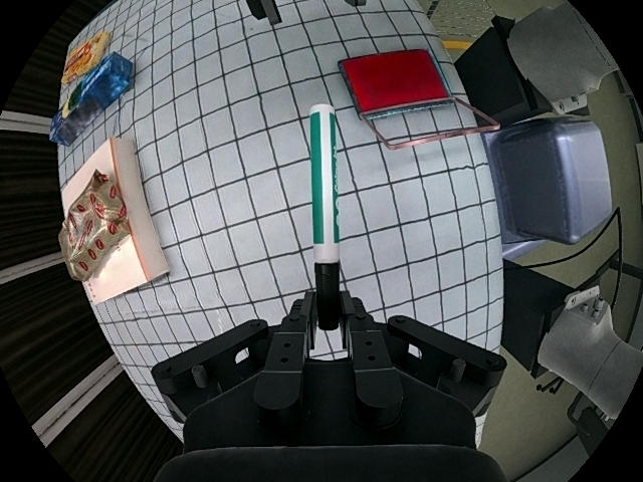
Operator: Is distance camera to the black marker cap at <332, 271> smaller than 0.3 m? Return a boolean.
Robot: true
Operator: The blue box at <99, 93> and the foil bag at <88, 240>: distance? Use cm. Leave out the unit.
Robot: 23.0
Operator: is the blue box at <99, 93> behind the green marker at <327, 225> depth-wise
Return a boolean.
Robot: true
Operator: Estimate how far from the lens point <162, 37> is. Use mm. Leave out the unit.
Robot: 215
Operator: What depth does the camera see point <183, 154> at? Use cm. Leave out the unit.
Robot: 24.7
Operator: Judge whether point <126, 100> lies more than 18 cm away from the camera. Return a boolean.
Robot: true
